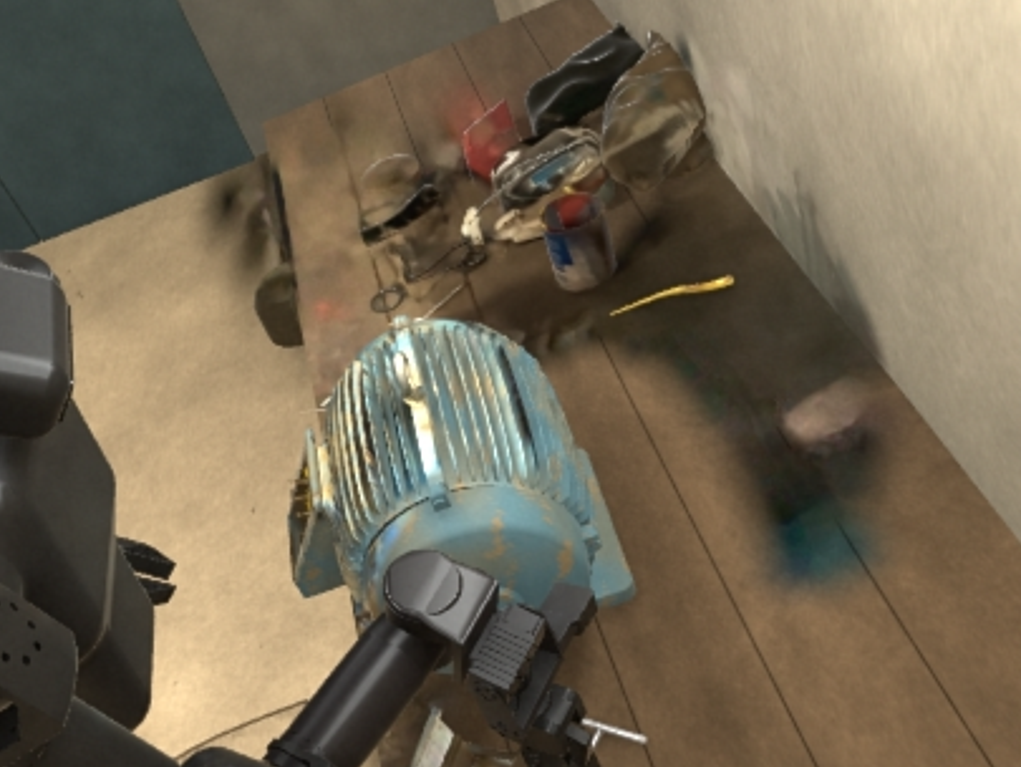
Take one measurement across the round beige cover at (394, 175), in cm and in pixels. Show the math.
Actual size ≈ 11.6 cm
Edge pixels: (363, 186), (420, 167)
Size in the image = √((420 - 363)² + (186 - 167)²) = 60 px
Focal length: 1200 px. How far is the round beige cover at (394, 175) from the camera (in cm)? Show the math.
Depth = focal length × actual size / size in the image = 1200 × 11.6 / 60 = 232.0 cm
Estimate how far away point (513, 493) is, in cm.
130.8
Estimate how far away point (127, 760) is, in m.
0.93
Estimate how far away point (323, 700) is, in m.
1.10
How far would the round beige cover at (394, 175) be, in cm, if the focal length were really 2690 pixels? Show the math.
Depth = focal length × actual size / size in the image = 2690 × 11.6 / 60 = 520.1 cm
